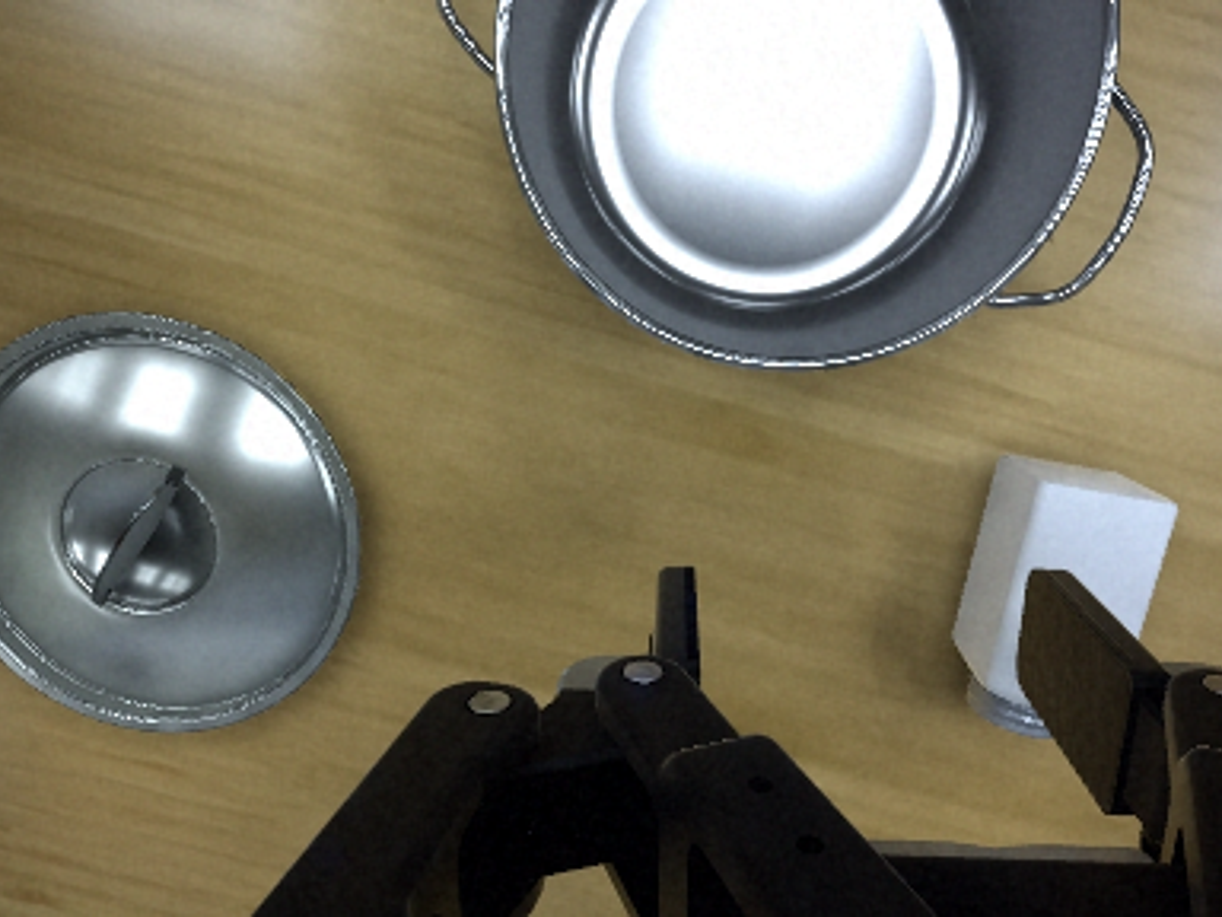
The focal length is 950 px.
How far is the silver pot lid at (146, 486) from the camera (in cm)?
27.7
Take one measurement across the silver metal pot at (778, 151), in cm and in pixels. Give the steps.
Real span ≈ 13.1 cm
Edge pixels: (519, 186), (1148, 186)
Span in the image = 1148 - 519 = 629 px
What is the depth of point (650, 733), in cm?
10.5
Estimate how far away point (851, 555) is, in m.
0.265
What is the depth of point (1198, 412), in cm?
25.3
